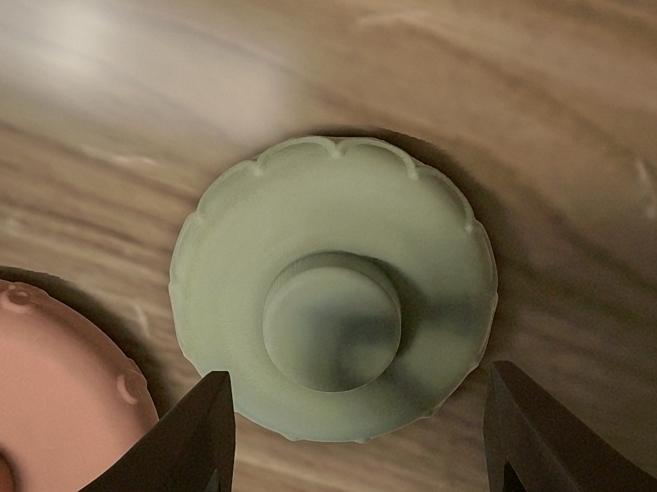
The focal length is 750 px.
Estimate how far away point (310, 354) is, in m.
0.139
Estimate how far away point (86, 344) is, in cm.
15.5
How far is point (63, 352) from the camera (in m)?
0.152
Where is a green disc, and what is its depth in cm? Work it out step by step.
Pixel: (389, 289)
Endpoints: (169, 283), (497, 294)
Size in pixels = √((497 − 169)² + (294 − 283)²) = 328 px
Physical size ≈ 6.5 cm
Depth = focal length × physical size ÷ size in pixels = 750 × 6.5 ÷ 328 = 14.9 cm
